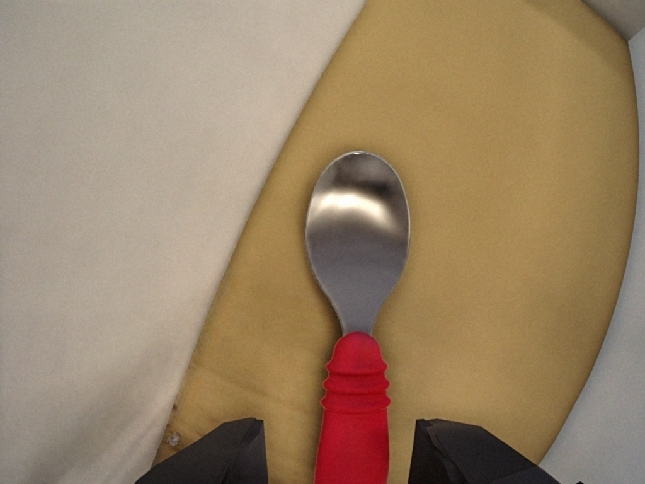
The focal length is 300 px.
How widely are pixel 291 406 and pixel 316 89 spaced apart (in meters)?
0.102

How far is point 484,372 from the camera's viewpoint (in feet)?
0.277

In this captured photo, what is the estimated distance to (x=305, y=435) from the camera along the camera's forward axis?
8.4cm

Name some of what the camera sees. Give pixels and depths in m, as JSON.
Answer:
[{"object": "red handled spoon", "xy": [369, 201], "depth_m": 0.085}]

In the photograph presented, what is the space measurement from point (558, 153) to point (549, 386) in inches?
3.47

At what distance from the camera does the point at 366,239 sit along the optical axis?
87 millimetres

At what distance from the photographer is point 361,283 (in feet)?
0.278

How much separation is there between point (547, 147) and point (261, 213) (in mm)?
105

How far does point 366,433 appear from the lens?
0.069m

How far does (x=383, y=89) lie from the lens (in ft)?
0.294

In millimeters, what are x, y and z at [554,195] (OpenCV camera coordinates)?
(84, -17, 86)

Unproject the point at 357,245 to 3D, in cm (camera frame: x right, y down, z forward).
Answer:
(1.0, 0.1, 8.7)

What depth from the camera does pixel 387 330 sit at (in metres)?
0.086

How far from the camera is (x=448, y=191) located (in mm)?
87
